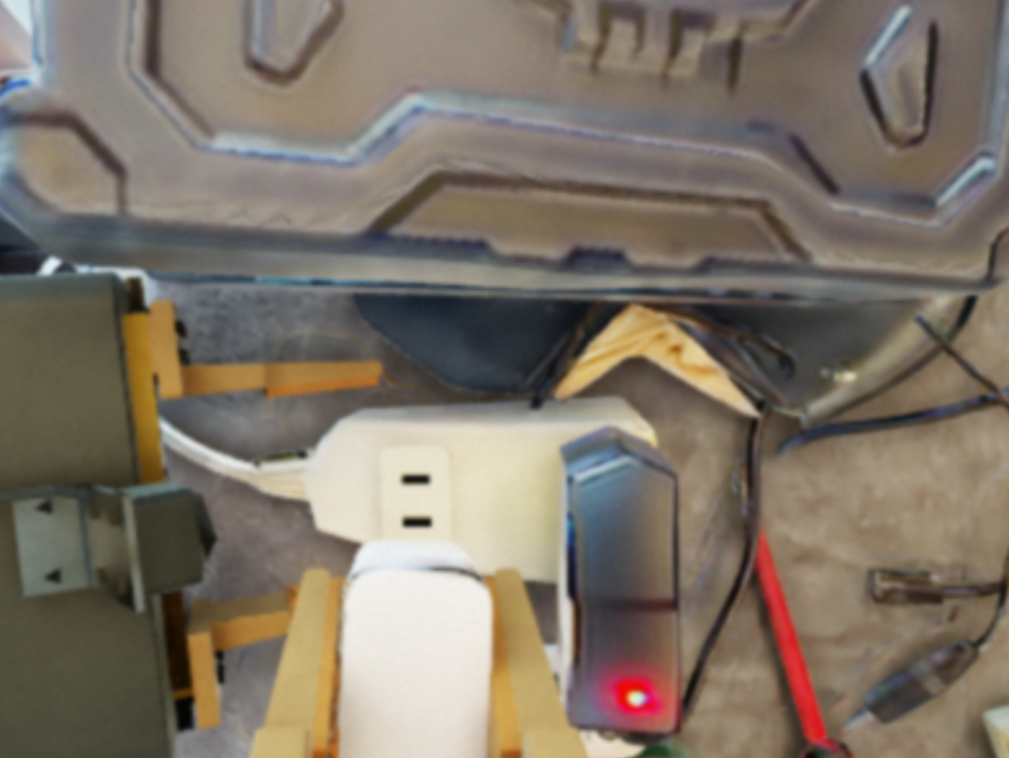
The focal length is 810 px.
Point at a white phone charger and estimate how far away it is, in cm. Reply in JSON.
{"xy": [432, 746], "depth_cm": 12.1}
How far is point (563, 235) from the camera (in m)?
0.149
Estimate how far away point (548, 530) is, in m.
0.236
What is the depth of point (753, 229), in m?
0.155
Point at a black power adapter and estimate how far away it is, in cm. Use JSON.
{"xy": [625, 489], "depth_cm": 18.7}
